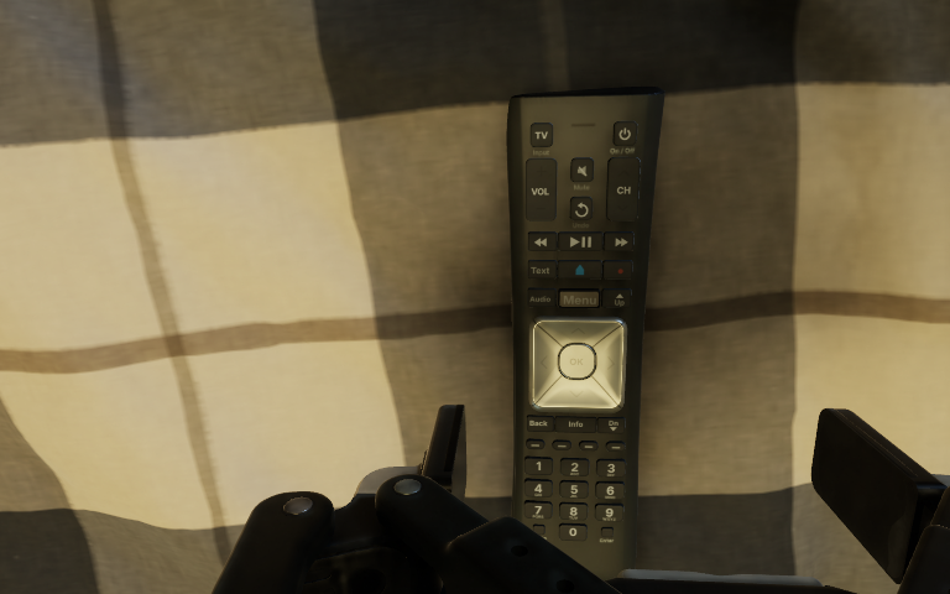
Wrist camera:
Input: how much to move the arm left or right and up or down so it lines up with the remote control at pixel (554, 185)
Report lengths in cm. Digits only. Use signs: + is right and down.
Output: -1.8, -5.8
Input: What's the approach-axis offset to the remote control from the fingertips, in cm? Digits only.
Output: 5.1
Input: Please find the distance between the spot at pixel (875, 293) and the gripper's fingertips. Report lengths in cm. Digits only.
Output: 11.5
